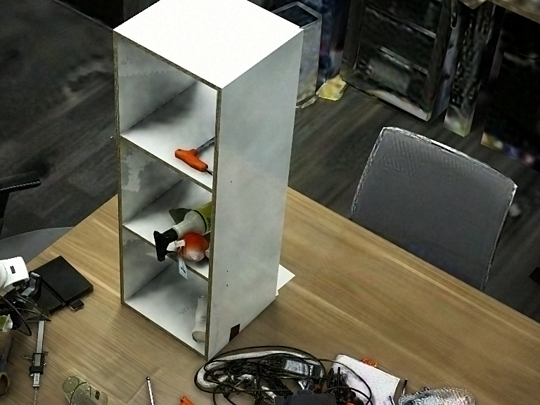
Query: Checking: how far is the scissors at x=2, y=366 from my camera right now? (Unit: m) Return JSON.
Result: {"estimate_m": 3.04}
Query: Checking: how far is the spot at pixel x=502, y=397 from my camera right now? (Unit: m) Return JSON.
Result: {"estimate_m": 3.09}
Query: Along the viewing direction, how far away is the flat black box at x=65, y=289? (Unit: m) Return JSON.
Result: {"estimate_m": 3.22}
